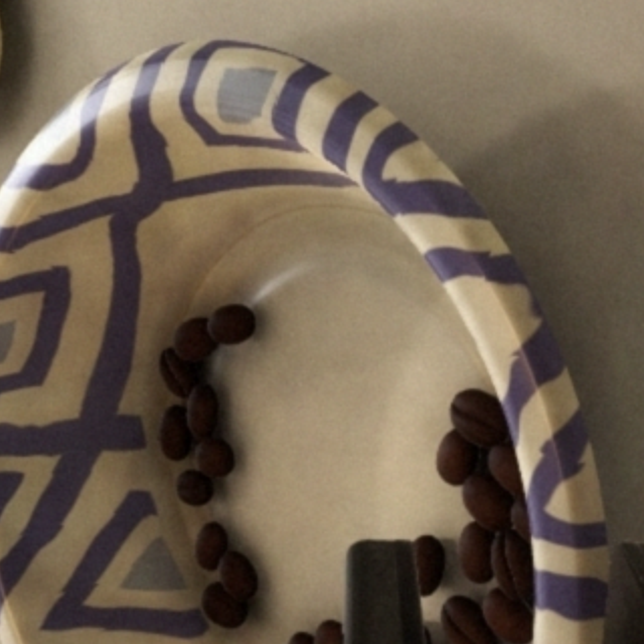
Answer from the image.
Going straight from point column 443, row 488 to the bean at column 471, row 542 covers 0.5 inches.
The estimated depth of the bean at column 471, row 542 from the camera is 9.6 inches.
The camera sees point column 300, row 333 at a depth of 10.7 inches.
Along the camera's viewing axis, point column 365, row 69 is 10.0 inches out.
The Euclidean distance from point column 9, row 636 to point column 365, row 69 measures 5.1 inches.
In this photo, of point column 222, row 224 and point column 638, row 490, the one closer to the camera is point column 638, row 490.
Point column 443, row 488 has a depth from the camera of 9.9 inches.
